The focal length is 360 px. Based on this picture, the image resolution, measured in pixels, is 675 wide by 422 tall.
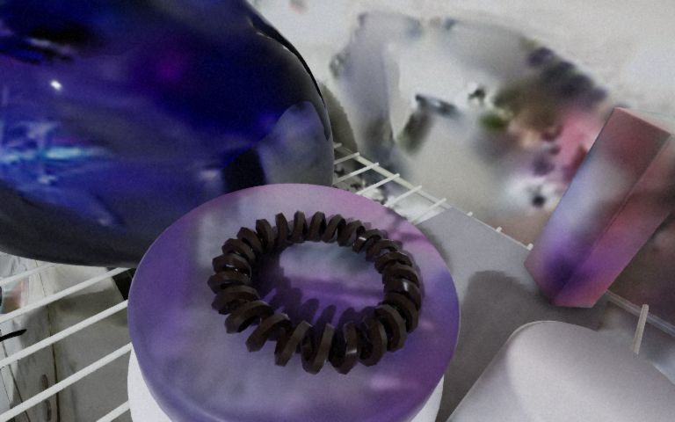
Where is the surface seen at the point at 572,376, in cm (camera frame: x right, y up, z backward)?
(4.9, -3.5, -7.5)

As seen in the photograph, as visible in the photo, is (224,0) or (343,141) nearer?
(224,0)

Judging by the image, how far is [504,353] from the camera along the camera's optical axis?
80 millimetres

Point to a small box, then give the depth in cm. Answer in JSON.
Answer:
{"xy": [625, 167], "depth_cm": 17.4}

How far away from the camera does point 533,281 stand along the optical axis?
0.765 ft

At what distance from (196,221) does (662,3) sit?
10.08 inches

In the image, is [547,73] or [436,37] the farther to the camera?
[436,37]

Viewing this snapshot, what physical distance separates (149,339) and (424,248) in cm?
8.1

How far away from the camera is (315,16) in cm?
35.2

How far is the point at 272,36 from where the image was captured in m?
0.237

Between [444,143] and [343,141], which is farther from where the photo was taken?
[343,141]

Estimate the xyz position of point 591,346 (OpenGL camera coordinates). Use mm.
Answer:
(59, -31, -82)

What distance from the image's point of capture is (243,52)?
0.196m

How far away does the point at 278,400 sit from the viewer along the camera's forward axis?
0.071 m

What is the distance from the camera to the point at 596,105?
22.2cm

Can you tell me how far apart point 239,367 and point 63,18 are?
0.169 meters

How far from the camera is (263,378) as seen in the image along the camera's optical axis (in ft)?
0.244

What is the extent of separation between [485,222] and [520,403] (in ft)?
0.817
